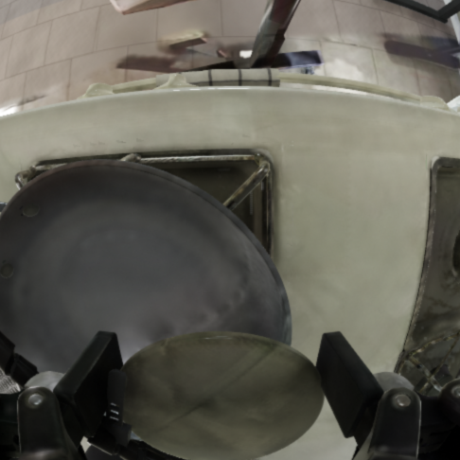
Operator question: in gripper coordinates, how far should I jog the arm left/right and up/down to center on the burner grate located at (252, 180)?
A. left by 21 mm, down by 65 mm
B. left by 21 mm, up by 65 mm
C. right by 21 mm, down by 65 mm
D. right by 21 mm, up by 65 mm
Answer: D
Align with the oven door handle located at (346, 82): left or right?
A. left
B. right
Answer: B
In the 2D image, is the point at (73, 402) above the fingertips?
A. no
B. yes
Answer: A
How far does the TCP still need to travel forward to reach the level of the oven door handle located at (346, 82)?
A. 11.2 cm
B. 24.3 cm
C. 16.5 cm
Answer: B
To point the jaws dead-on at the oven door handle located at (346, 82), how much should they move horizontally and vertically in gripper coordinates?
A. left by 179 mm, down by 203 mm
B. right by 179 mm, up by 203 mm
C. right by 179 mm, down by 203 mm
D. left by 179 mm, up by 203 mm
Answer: B
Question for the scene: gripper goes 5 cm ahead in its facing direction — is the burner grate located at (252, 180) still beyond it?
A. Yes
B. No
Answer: A
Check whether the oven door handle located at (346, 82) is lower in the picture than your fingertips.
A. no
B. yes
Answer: A
